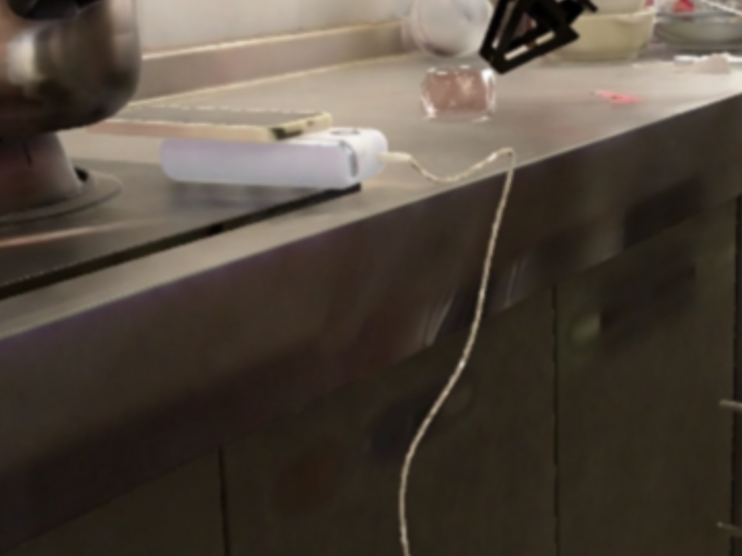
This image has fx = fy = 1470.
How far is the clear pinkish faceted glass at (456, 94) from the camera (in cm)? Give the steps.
Real span: about 6.8 cm
Edges: (420, 94), (494, 94)
Apparent span = 494 - 420 = 74 px
Depth = focal length * real span / apparent span = 1470 * 6.8 / 74 = 135.1 cm
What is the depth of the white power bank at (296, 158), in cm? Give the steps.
Real span: about 17.6 cm
Edges: (160, 158), (410, 158)
Apparent span = 410 - 160 = 250 px
Depth = focal length * real span / apparent span = 1470 * 17.6 / 250 = 103.5 cm
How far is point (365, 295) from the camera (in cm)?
94.0
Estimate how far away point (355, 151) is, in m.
0.981
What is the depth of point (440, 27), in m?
1.962
